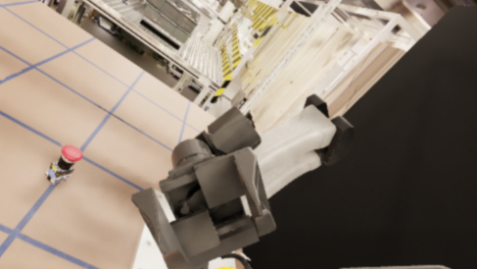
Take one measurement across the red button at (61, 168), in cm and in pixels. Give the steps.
Physical size ≈ 8.7 cm
Endpoints: (51, 183), (77, 147)
Size in the image = √((77 − 51)² + (183 − 147)²) = 44 px
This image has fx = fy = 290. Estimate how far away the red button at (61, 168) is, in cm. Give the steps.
Distance = focal length × physical size ÷ size in the image = 290 × 8.7 ÷ 44 = 57.3 cm
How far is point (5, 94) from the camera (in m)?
0.669
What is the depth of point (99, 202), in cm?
60.5
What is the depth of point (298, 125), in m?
0.481
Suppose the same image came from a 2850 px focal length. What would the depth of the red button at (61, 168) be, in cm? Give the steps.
Distance = focal length × physical size ÷ size in the image = 2850 × 8.7 ÷ 44 = 563.5 cm
